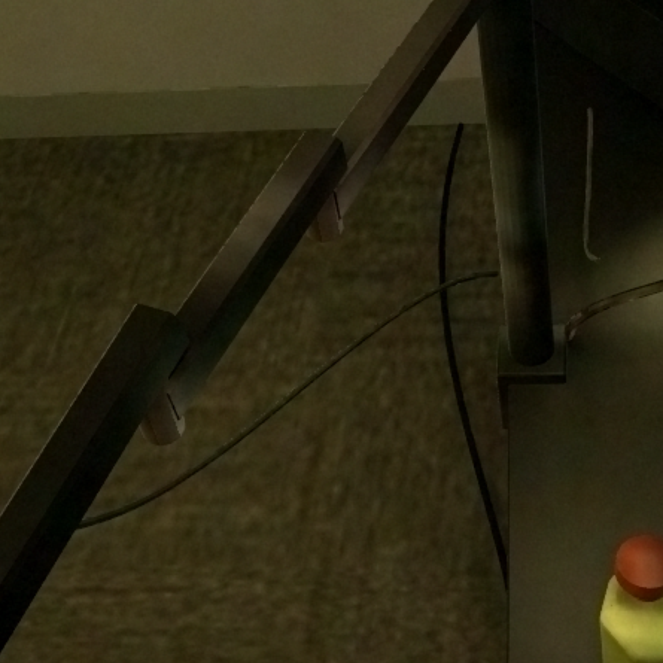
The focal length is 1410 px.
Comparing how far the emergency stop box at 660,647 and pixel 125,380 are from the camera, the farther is the emergency stop box at 660,647.
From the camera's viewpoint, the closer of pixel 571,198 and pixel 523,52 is pixel 523,52.
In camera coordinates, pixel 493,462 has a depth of 82.5in.
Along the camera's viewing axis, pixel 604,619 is 31.3in out.
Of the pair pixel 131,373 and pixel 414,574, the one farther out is pixel 414,574.
